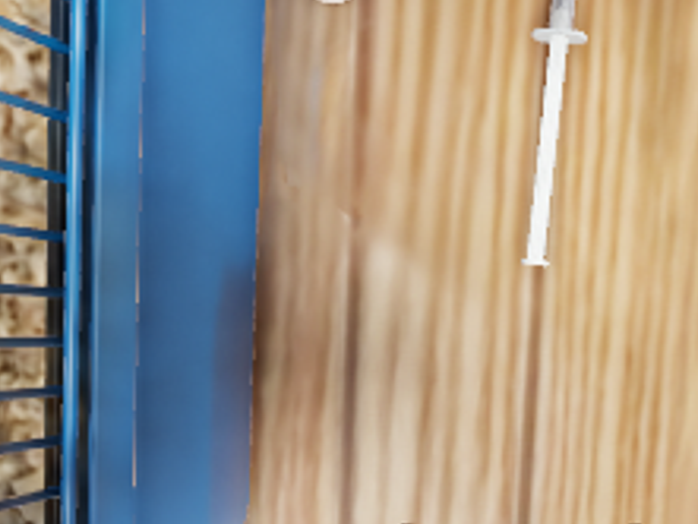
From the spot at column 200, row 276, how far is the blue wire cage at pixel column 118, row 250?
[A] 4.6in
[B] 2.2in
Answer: [B]
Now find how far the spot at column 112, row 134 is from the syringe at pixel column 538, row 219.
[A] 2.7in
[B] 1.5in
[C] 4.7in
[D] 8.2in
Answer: [C]
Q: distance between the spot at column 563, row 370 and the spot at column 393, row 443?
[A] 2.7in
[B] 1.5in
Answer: [A]
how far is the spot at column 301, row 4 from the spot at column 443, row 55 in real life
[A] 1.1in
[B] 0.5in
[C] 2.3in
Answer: [C]
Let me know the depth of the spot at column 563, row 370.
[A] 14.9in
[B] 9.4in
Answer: [B]
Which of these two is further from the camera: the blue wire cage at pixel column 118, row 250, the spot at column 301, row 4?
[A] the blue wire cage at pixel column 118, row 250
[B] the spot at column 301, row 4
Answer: [B]
